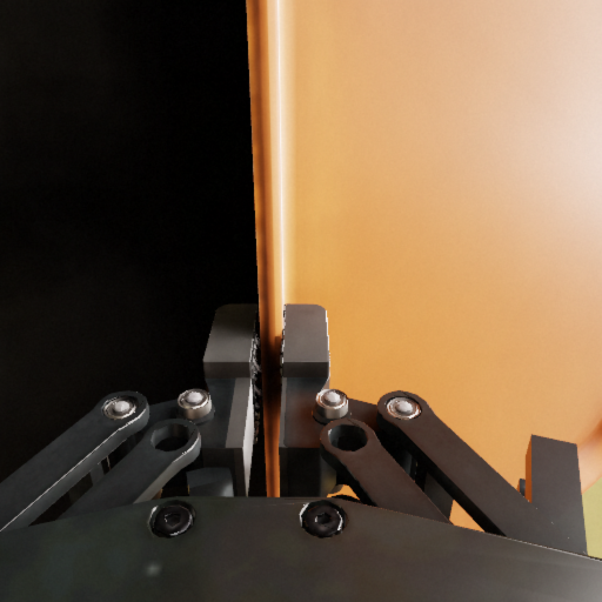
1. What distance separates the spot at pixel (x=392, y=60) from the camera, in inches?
4.1 in
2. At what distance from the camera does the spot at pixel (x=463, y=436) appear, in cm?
19.2 cm
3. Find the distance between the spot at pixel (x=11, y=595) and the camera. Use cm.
5.4 cm
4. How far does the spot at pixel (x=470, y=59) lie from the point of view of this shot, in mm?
118 mm
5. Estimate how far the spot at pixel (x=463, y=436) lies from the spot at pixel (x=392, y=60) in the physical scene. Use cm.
13.0 cm
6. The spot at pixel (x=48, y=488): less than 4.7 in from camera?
yes
